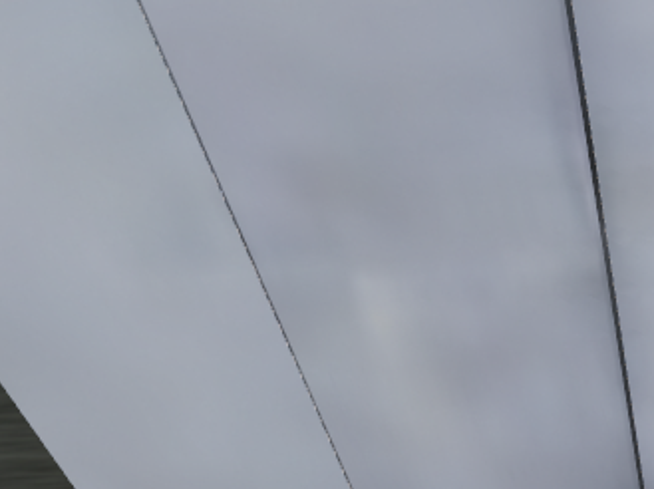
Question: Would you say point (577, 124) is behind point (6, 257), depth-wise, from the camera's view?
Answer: no

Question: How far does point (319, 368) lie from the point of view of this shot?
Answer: 6.1 ft

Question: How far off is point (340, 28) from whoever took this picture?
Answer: 4.6 ft

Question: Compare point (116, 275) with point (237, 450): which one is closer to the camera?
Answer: point (116, 275)

